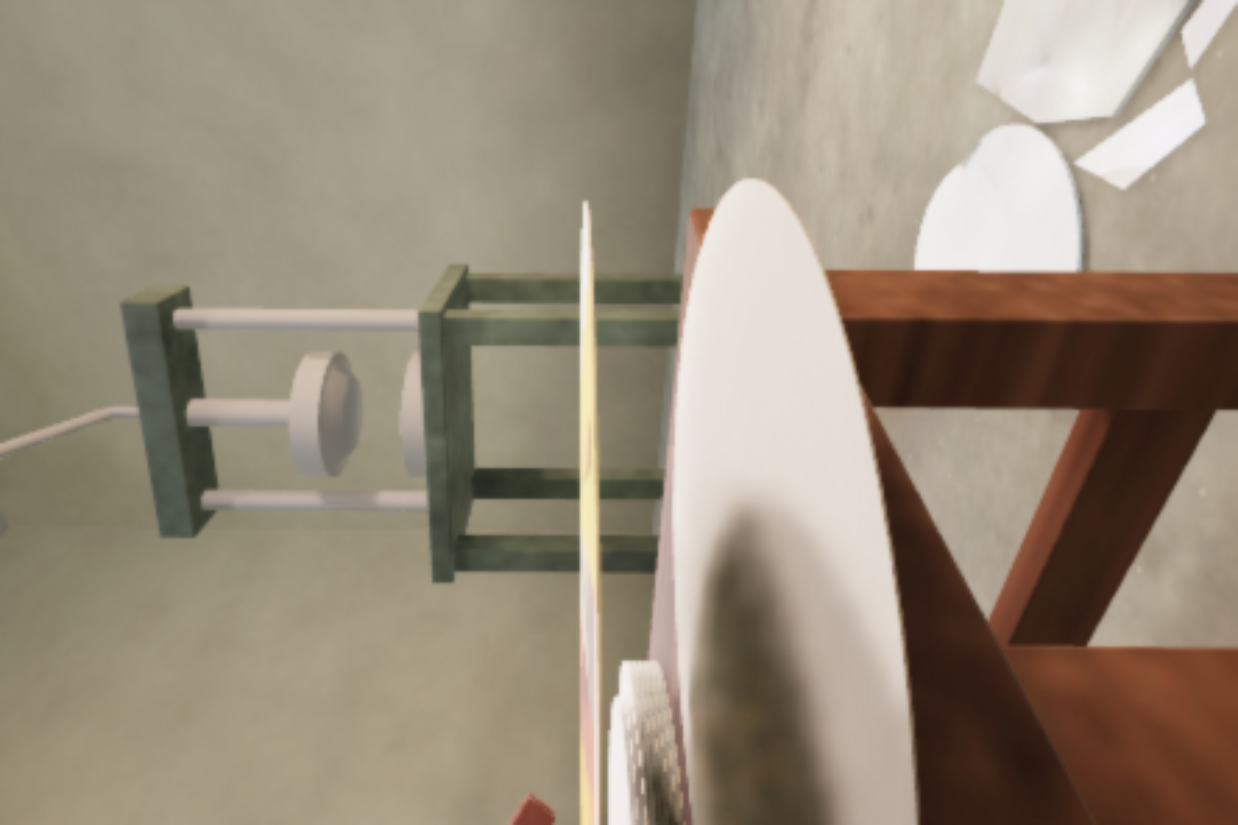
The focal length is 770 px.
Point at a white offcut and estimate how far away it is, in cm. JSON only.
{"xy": [1130, 154], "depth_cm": 47.8}
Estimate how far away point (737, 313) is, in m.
0.181
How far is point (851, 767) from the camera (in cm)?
10.6
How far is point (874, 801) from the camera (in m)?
0.098
